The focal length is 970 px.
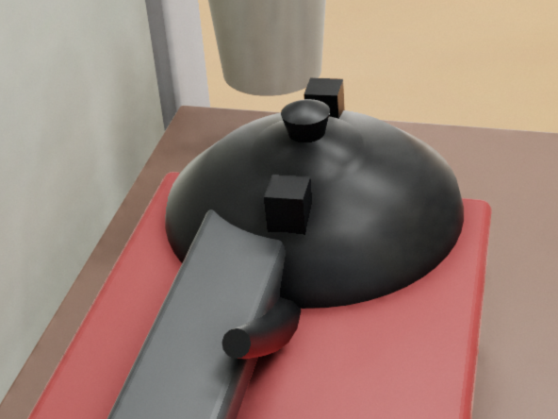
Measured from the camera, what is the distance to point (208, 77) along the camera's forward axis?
1.732 meters

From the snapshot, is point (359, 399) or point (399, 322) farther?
point (399, 322)

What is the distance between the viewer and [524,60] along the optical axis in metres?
1.716

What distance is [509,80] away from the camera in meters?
1.663

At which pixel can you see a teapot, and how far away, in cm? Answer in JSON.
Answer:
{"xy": [365, 220], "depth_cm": 29.9}

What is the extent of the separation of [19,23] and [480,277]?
210 mm

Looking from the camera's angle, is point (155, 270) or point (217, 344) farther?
point (155, 270)

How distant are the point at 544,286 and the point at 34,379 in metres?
0.204

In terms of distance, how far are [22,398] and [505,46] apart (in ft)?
5.039

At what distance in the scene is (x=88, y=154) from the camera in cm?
46.4

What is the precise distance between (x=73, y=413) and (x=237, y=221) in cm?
7.8

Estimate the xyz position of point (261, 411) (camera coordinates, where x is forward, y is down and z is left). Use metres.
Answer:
(0.263, 0.055, 0.005)

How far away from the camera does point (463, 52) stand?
175.4cm

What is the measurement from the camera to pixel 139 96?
52.2 centimetres

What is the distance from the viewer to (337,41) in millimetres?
1817

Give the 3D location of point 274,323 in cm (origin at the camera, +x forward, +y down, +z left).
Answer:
(27.3, 3.2, 0.1)

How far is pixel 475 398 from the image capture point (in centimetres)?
34.6

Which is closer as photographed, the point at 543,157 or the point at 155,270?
the point at 155,270
